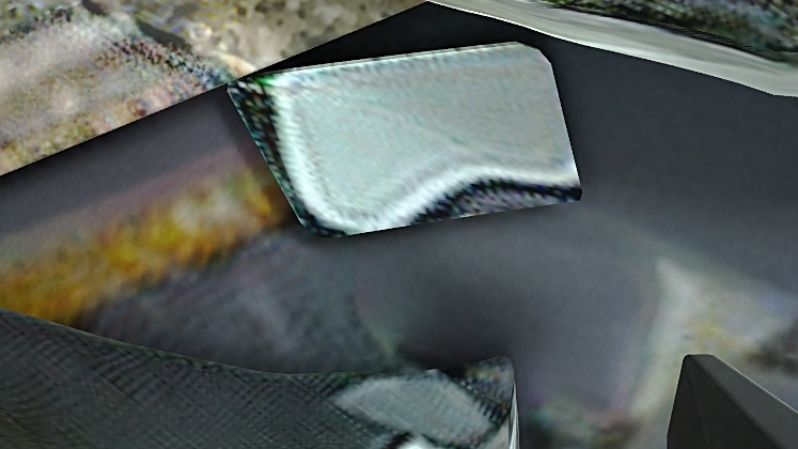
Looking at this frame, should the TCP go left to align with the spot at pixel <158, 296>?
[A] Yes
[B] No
A
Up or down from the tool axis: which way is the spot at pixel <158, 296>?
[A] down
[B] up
A
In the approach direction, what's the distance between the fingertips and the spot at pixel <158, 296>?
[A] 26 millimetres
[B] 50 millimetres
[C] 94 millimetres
C
